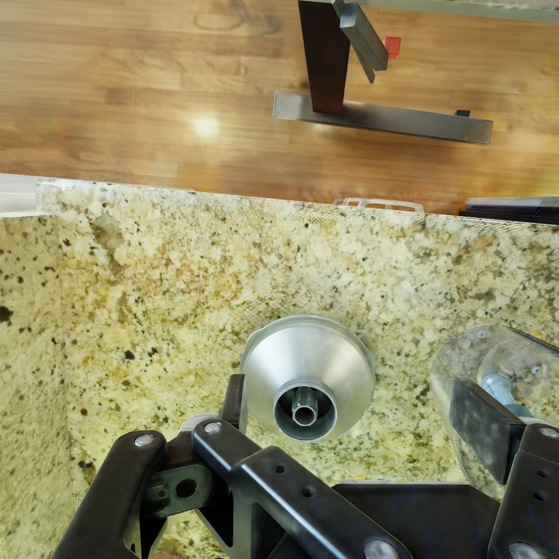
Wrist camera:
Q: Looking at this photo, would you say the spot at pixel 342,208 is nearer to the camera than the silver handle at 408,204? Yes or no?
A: Yes
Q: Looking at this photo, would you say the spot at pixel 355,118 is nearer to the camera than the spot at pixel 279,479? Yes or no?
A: No
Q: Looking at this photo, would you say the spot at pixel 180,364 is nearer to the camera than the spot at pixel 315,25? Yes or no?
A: Yes
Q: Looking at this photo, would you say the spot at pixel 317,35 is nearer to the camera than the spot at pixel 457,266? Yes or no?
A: No
